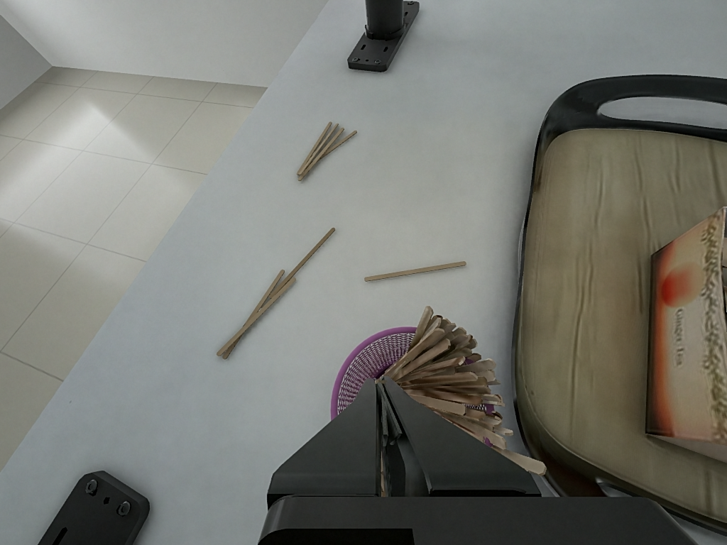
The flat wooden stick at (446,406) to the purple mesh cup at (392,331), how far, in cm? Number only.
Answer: 5.4
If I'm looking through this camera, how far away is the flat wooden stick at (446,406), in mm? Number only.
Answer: 170
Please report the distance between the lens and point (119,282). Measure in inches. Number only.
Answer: 55.4
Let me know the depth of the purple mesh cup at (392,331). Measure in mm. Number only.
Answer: 178
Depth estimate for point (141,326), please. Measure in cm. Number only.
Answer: 31.4
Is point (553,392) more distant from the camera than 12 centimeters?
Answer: Yes
